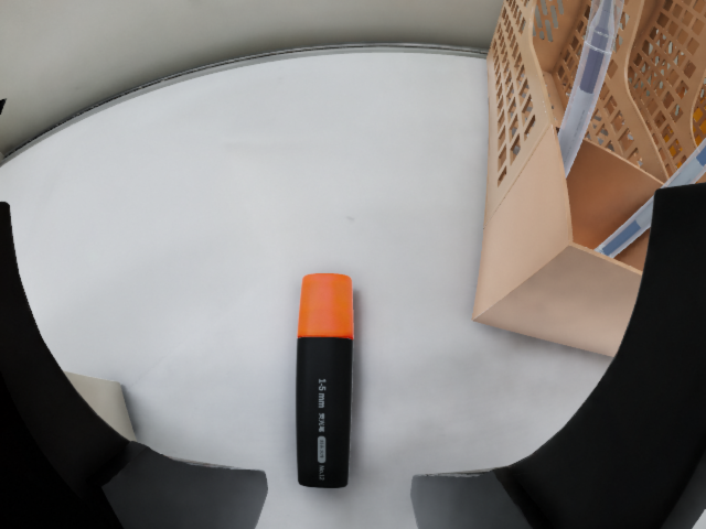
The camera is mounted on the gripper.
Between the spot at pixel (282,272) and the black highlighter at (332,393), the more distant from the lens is the spot at pixel (282,272).
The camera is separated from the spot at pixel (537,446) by thirteen centimetres.
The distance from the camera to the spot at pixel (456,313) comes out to sixteen centimetres.
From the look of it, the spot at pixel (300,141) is twenty-two centimetres from the camera.
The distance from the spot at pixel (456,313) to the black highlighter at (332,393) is eight centimetres.
